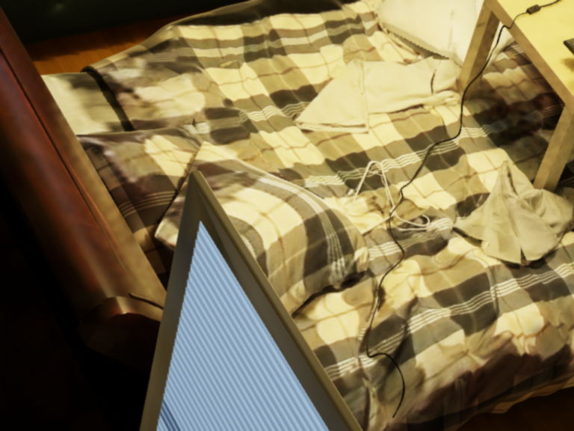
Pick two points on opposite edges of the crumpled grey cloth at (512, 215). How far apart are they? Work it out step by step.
Actual size ≈ 25.8 cm
Opposite edges: (488, 196), (554, 249)
Size in the image = √((554 − 488)² + (249 − 196)²) = 85 px
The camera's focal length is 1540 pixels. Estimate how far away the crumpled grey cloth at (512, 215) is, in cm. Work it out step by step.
Depth = focal length × actual size ÷ size in the image = 1540 × 25.8 ÷ 85 = 467.4 cm
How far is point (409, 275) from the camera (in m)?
4.458
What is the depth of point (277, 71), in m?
5.029
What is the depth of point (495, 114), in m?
5.117
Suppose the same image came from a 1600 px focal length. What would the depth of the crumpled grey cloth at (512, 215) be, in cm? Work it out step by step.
Depth = focal length × actual size ÷ size in the image = 1600 × 25.8 ÷ 85 = 485.6 cm
